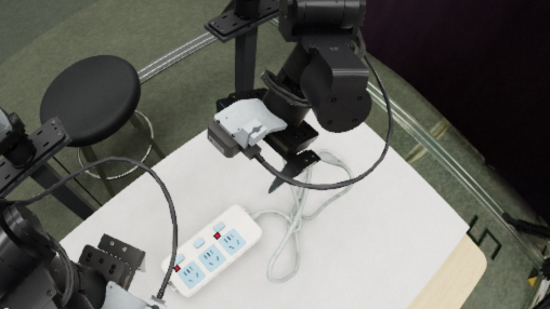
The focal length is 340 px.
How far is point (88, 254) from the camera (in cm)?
35.5
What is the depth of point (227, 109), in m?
0.365
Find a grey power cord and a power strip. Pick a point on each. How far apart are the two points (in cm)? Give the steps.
Grey power cord: at (292, 227), depth ~ 45.1 cm
Power strip: at (226, 239), depth ~ 53.9 cm
Difference in the image plane ~ 10.3 cm
Depth difference = 53.9 - 45.1 = 8.8 cm
Distance = sqrt(difference in the image plane**2 + depth difference**2) = sqrt(10.3**2 + 8.8**2) = 13.5 cm
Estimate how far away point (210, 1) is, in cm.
170.4
